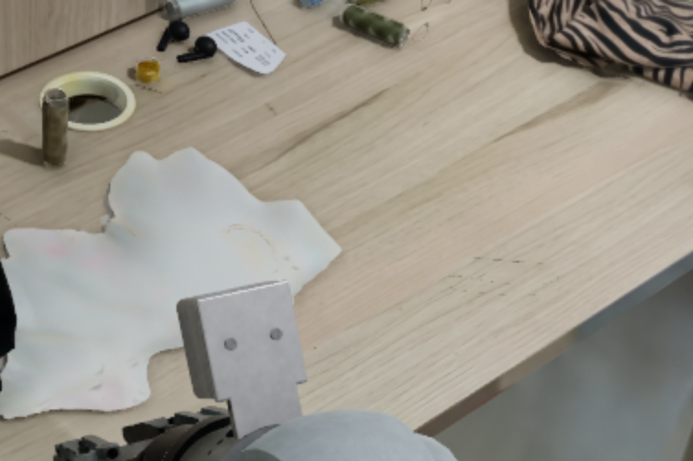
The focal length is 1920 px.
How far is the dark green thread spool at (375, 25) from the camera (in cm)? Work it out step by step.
Real size ≈ 5.7 cm
Opposite edges: (342, 11), (407, 38)
Apparent size = √((407 − 342)² + (38 − 11)²) = 70 px
Distance from the camera = focal length × real size ÷ apparent size = 1920 × 5.7 ÷ 70 = 156.3 cm
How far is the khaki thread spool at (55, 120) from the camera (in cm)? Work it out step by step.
Real size ≈ 6.1 cm
Opposite edges: (55, 88), (55, 168)
Apparent size = 168 − 88 = 80 px
Distance from the camera = focal length × real size ÷ apparent size = 1920 × 6.1 ÷ 80 = 146.4 cm
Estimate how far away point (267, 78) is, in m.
1.513
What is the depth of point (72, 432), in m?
1.226
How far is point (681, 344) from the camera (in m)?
1.718
